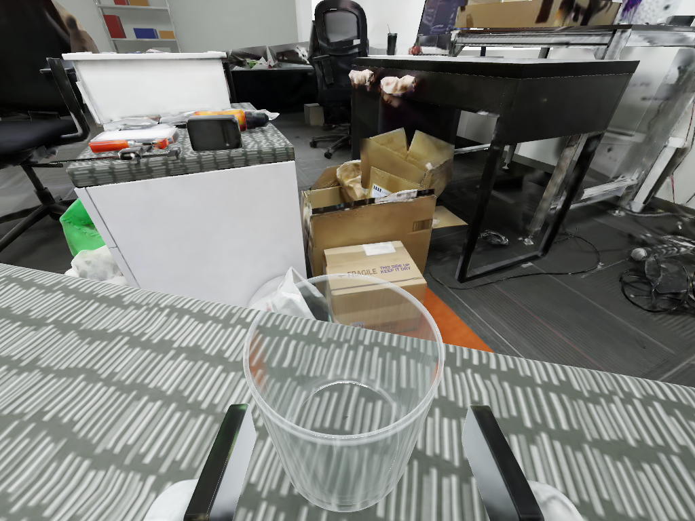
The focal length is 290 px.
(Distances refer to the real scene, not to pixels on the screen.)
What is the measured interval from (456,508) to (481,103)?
3.389 feet

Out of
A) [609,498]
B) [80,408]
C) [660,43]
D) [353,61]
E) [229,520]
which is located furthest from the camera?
[353,61]

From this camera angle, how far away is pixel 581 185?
131.0 cm

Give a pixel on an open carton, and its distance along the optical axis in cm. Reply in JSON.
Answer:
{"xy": [368, 214], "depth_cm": 98.4}

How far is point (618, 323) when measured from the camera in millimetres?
1018

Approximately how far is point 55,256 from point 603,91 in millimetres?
2245

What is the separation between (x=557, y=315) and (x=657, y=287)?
48.4cm

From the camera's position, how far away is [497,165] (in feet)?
2.99

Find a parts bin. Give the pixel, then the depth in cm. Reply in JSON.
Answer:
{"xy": [110, 84], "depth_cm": 85.2}

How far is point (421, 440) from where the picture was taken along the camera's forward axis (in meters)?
0.17

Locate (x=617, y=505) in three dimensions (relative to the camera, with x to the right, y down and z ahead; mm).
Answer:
(136, 123, 147)

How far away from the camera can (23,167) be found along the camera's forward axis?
1329 mm

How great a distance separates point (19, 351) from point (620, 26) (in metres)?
1.58

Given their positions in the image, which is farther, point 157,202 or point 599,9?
point 599,9

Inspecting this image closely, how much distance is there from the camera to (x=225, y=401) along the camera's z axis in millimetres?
190

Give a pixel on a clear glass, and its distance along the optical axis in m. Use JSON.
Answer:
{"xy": [331, 365], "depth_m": 0.193}

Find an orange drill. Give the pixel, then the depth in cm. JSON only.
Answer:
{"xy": [215, 124], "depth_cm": 67.0}

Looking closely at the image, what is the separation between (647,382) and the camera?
20.3 cm

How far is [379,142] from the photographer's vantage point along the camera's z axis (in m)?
1.11

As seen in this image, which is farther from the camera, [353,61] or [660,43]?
[353,61]

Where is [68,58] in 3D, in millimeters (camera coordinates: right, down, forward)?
(-740, -537, 778)
